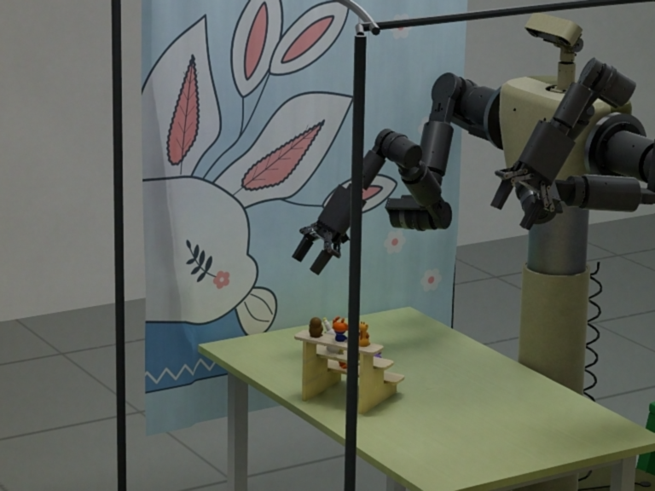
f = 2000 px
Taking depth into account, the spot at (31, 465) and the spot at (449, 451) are 6.7 ft apart.
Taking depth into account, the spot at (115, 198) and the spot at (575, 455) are 4.0 ft apart.
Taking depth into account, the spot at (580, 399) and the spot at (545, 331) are 0.7 ft apart.
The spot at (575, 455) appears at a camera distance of 13.6 ft.
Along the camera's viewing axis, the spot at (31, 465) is 19.2 ft out.
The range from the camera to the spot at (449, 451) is 13.6 ft.
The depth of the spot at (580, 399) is 14.6 ft.
